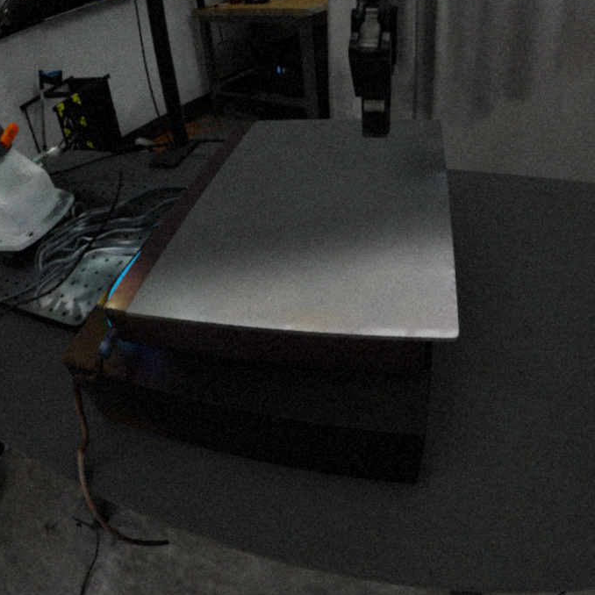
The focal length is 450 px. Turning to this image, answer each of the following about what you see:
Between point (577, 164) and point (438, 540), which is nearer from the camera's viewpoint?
point (438, 540)

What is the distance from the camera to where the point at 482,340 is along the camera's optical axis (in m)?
0.434

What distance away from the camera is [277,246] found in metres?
0.362

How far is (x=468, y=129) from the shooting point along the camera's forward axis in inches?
74.84

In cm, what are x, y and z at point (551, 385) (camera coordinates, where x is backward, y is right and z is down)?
(-38.0, 23.6, 9.3)

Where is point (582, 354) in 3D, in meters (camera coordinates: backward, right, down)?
(-0.396, 0.284, 0.069)

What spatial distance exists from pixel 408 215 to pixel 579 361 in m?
0.235

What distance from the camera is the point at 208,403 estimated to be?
319mm

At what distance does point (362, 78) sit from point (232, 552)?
1.123 meters

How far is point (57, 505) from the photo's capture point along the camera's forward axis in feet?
3.723

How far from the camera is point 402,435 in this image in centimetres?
28.3

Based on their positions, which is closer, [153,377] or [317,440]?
[317,440]

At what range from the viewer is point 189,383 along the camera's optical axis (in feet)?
1.084

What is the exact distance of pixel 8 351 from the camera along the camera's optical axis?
1.627 ft

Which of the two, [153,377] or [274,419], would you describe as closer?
[274,419]

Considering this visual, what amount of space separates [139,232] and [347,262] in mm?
390

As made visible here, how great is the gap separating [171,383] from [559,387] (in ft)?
1.125
